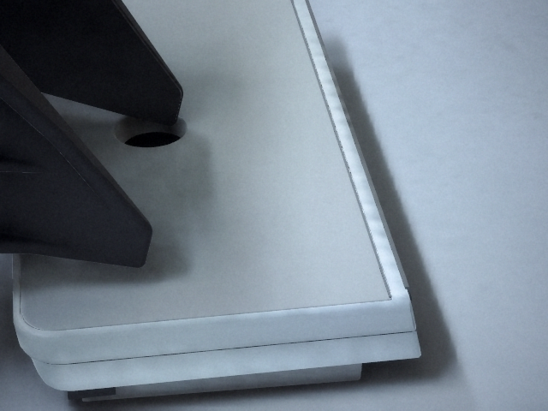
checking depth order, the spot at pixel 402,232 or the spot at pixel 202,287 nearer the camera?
The spot at pixel 202,287

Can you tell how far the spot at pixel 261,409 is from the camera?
Approx. 15.9 in

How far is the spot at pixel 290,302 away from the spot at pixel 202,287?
Approx. 0.9 in

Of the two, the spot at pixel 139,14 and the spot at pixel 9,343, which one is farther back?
The spot at pixel 139,14

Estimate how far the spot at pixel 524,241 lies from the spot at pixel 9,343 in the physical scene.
Approx. 5.9 in

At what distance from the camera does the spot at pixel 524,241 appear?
Approx. 18.2 in

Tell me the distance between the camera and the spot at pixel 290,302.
Approx. 15.7 in

